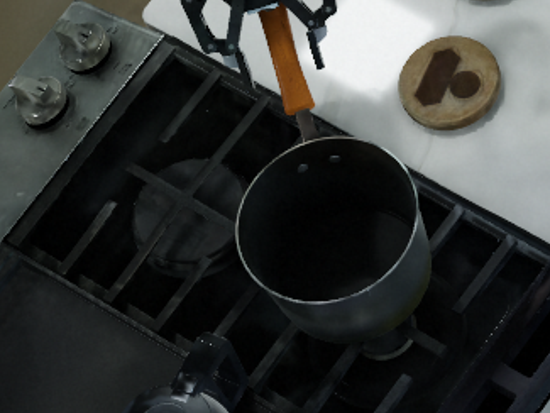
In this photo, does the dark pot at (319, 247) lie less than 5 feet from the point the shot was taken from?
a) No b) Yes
a) No

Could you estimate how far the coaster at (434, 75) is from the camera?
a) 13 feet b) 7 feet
a) 13 feet

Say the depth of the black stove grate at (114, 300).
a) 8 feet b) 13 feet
b) 13 feet

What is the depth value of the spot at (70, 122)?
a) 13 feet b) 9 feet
a) 13 feet

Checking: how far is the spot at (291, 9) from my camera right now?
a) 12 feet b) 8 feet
a) 12 feet

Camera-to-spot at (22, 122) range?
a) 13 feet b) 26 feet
a) 13 feet

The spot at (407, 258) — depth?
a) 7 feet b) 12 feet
b) 12 feet

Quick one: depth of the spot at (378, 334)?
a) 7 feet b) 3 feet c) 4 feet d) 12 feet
d) 12 feet

